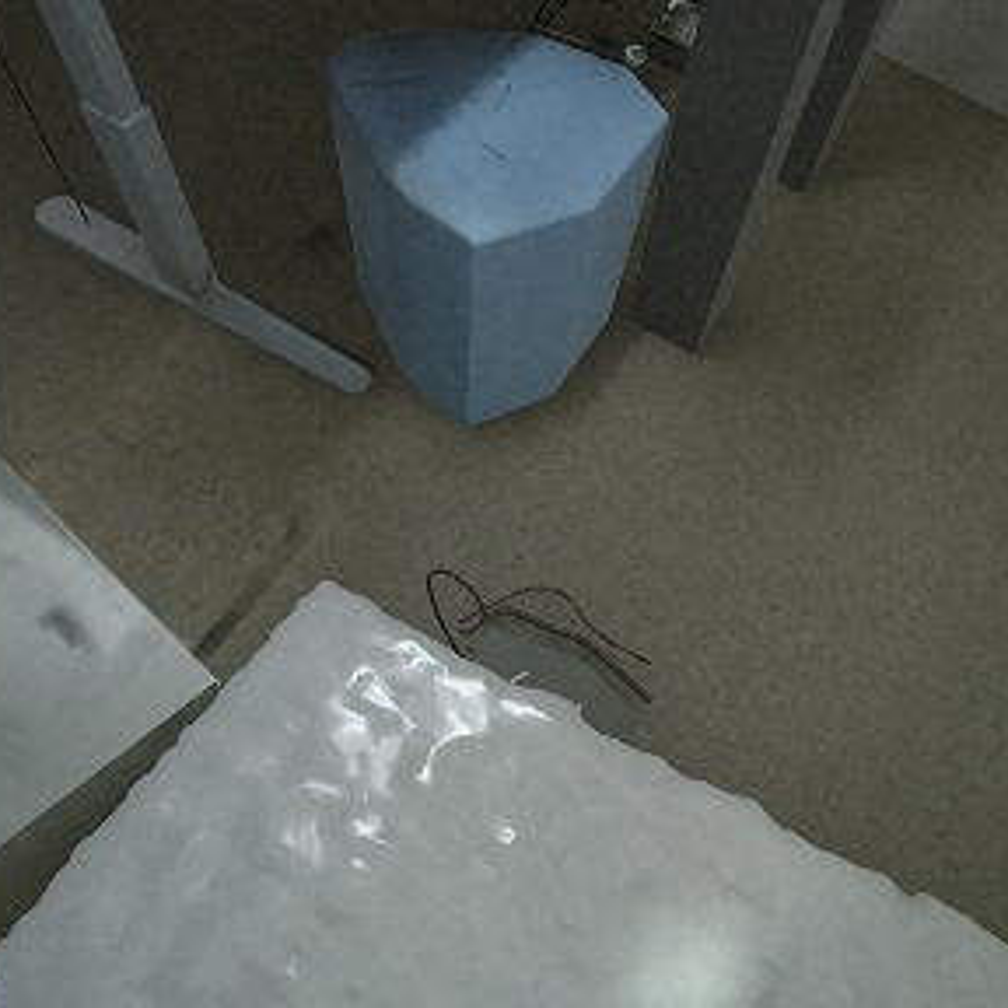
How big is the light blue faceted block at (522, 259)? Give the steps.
True size ≈ 54.4 cm
Opposite edges: (485, 31), (546, 398)
Size in pixels = √((546 - 485)² + (398 - 31)²) = 372 px
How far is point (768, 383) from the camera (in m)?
1.586
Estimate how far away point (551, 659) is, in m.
1.270
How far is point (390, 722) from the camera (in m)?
0.930
